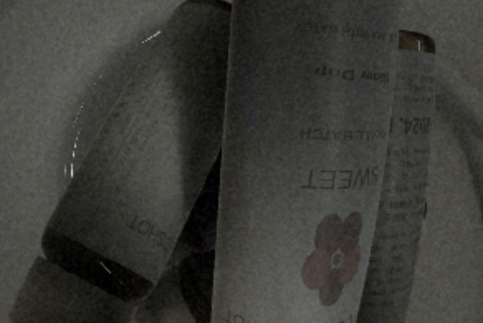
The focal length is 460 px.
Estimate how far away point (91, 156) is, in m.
0.082
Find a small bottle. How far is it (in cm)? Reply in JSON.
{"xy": [282, 305], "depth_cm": 5.8}
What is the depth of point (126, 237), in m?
0.074
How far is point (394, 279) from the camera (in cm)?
8.1
